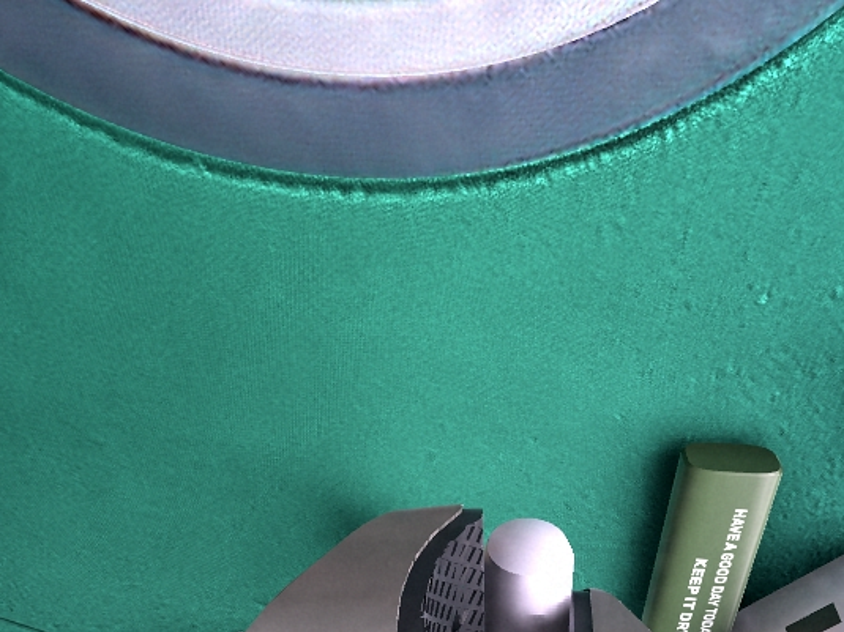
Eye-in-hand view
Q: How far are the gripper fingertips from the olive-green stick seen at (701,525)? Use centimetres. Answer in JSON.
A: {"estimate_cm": 7.9}
